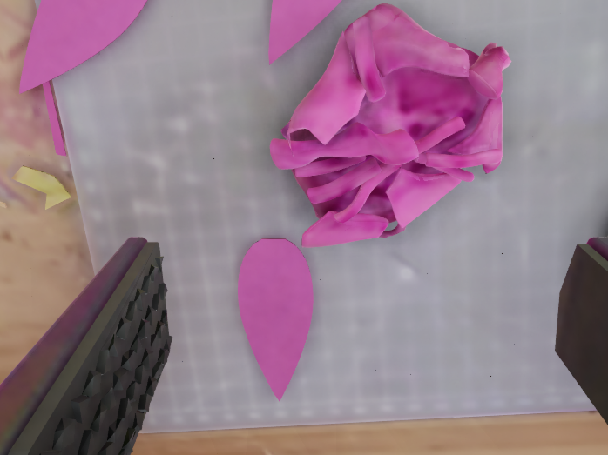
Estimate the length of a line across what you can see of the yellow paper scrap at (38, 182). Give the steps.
Physical size: about 1.7 cm
Edge pixels: (21, 167), (60, 201)
Apparent size = sqrt((60 - 21)^2 + (201 - 167)^2) = 52 px
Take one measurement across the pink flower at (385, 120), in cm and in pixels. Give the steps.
Physical size: about 6.1 cm
Edge pixels: (296, 180), (497, 46)
Apparent size = sqrt((497 - 296)^2 + (180 - 46)^2) = 242 px
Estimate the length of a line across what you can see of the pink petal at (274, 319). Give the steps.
Physical size: about 2.5 cm
Edge pixels: (241, 319), (310, 319)
Apparent size = 310 - 241 = 69 px
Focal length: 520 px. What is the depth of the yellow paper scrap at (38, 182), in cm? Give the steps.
Depth = focal length * physical size / apparent size = 520 * 1.7 / 52 = 17.0 cm
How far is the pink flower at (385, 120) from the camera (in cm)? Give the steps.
Depth = focal length * physical size / apparent size = 520 * 6.1 / 242 = 13.1 cm
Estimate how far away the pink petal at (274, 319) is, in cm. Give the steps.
Depth = focal length * physical size / apparent size = 520 * 2.5 / 69 = 18.8 cm
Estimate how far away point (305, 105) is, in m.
0.128
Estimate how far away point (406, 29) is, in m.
0.131
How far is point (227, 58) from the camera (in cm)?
16.2
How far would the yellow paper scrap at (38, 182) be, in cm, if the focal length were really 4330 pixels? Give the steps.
Depth = focal length * physical size / apparent size = 4330 * 1.7 / 52 = 141.6 cm
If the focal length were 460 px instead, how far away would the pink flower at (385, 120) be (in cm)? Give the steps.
Depth = focal length * physical size / apparent size = 460 * 6.1 / 242 = 11.6 cm
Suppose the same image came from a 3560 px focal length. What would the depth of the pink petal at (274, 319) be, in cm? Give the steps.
Depth = focal length * physical size / apparent size = 3560 * 2.5 / 69 = 129.0 cm
